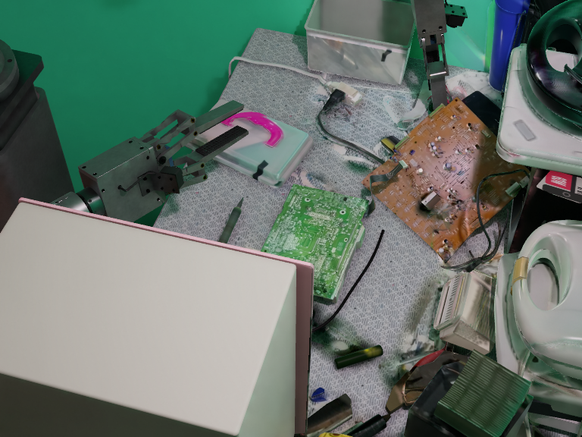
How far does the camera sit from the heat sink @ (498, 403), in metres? 0.87 m
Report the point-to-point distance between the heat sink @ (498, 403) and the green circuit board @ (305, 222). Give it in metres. 0.44 m
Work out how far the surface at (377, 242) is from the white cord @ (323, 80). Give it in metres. 0.33 m
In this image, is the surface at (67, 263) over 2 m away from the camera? No
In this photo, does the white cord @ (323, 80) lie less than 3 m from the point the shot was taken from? Yes
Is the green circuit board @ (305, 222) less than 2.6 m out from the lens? Yes
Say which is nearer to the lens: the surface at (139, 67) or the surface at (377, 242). The surface at (377, 242)
